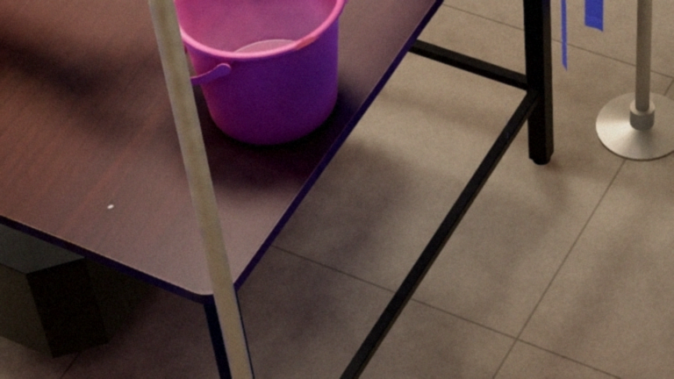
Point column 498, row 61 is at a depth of 3.62 meters.
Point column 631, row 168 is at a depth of 3.43 meters.
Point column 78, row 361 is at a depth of 3.28 meters.
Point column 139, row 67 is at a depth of 2.64 meters.
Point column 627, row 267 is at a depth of 3.30 meters.
